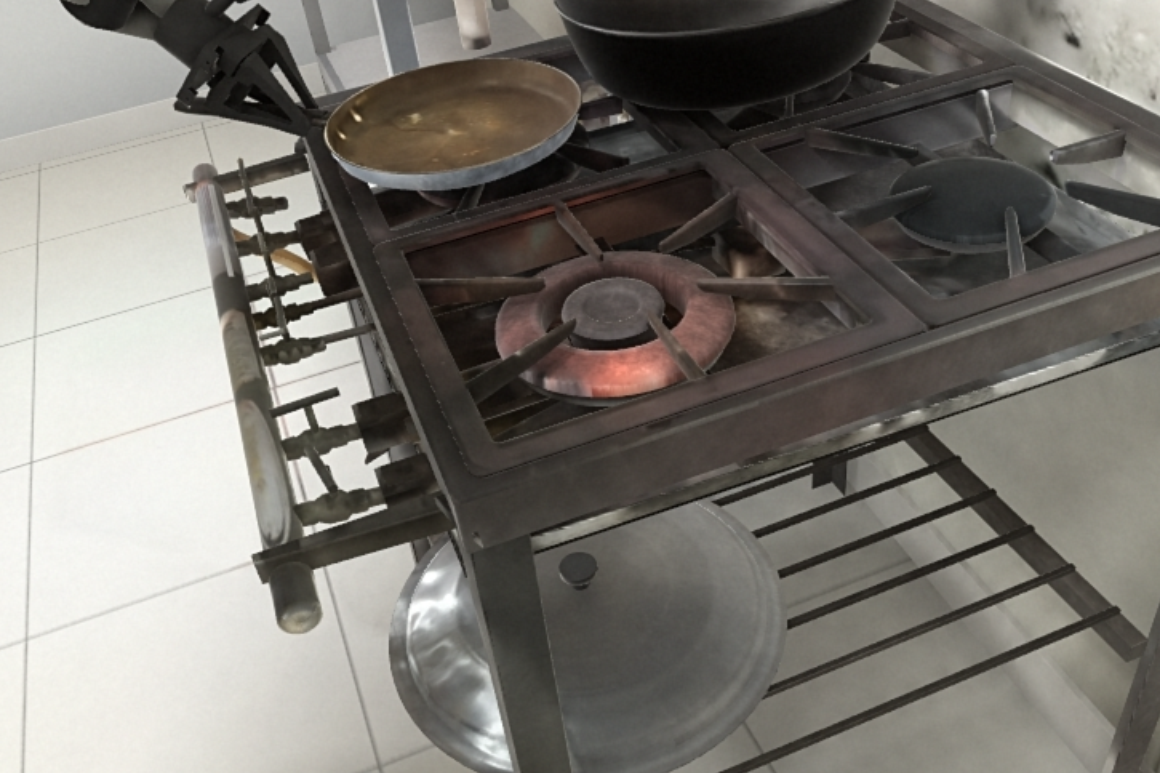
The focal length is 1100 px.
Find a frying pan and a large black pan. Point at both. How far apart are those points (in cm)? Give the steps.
Frying pan: at (372, 140), depth ≈ 97.5 cm
Large black pan: at (746, 71), depth ≈ 90.1 cm
Difference across the image ≈ 32.3 cm
Depth difference = 97.5 - 90.1 = 7.4 cm
Distance = √(difference across the image² + depth difference²) = √(32.3² + 7.4²) = 33.1 cm
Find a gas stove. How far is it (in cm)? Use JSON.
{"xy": [335, 234], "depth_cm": 102.0}
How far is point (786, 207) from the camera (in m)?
0.85
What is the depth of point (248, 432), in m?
0.78
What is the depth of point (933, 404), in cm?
81.7
